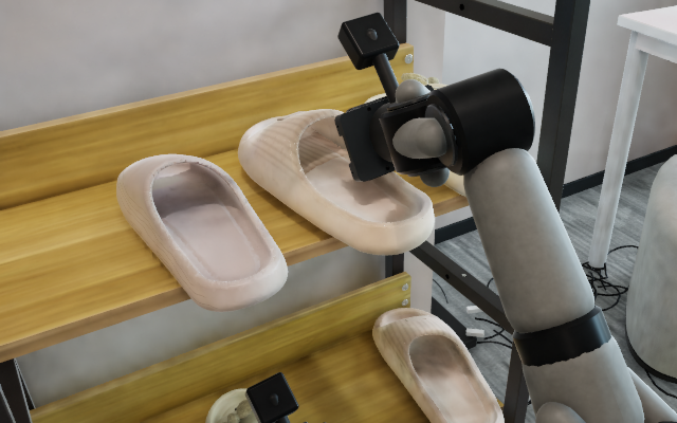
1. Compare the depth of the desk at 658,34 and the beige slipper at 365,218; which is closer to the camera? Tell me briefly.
the beige slipper
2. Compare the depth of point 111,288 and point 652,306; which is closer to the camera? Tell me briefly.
point 111,288
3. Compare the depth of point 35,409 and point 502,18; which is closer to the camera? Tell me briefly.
point 502,18
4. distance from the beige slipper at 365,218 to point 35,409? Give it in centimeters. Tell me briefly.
About 54.3 cm apart.
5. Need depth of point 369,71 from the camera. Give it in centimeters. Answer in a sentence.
It's 89.0 cm away.
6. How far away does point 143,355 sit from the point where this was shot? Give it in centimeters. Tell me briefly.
Roughly 98.9 cm from the viewpoint.
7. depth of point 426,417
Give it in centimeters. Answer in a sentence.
The camera is 95.6 cm from point 426,417.
